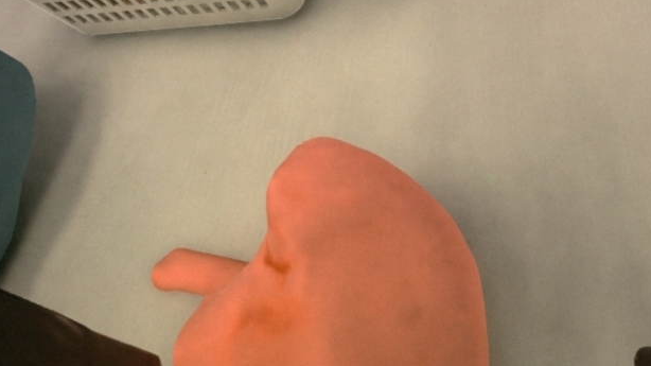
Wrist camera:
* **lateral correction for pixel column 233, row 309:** left
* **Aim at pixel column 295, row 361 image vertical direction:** down
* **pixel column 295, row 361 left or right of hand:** left
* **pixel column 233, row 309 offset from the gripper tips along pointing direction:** 2 inches
